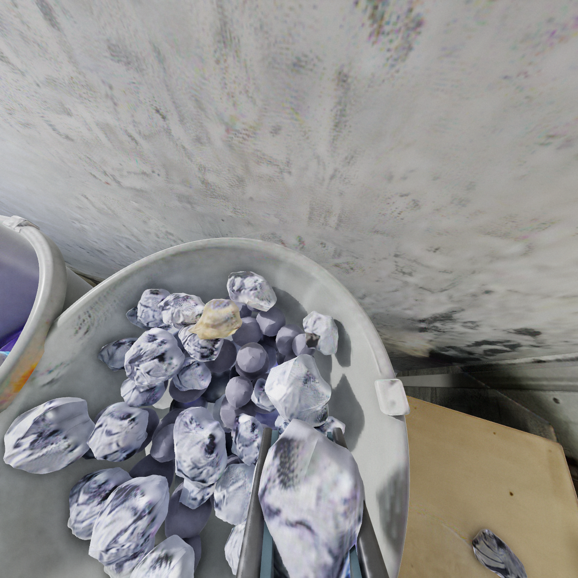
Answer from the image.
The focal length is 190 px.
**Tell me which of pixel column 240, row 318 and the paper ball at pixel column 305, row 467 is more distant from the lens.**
pixel column 240, row 318

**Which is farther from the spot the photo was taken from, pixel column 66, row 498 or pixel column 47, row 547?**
pixel column 66, row 498

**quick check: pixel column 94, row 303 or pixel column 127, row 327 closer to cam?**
pixel column 94, row 303

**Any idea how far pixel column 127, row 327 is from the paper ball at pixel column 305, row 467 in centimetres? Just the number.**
24.3

